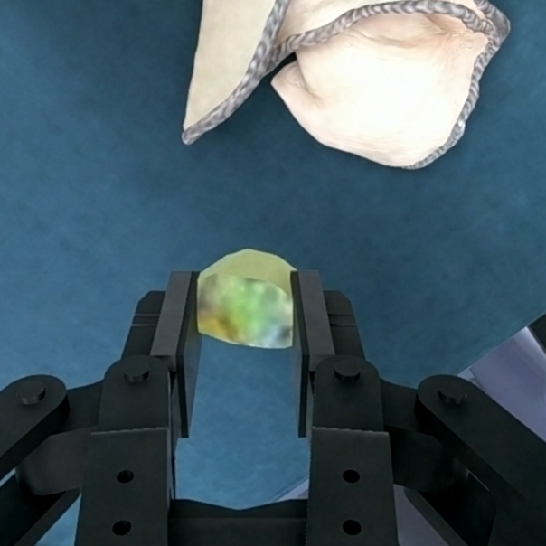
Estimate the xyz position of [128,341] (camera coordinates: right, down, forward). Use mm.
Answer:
(-31, 15, 141)

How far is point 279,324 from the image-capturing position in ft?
0.515

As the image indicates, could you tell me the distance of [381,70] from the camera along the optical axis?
276mm

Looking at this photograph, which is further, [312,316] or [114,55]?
[114,55]

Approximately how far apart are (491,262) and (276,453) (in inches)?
7.31

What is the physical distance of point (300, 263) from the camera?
372mm

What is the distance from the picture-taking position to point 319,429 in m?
0.105

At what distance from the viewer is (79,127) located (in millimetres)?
328

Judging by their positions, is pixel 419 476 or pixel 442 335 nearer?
pixel 419 476

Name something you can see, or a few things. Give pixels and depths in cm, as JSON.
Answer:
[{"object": "cream cloth", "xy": [366, 73], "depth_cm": 27.7}, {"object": "small sweet packet", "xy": [230, 292], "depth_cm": 15.7}]

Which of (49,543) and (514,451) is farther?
(49,543)

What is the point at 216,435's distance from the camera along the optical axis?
0.431 meters

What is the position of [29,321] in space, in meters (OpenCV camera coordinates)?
(-0.142, 0.028, 0.382)

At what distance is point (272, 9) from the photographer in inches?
10.50

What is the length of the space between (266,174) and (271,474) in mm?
215

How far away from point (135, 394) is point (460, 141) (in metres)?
0.269

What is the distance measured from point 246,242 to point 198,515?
0.889 feet

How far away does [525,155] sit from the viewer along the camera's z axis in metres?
0.348
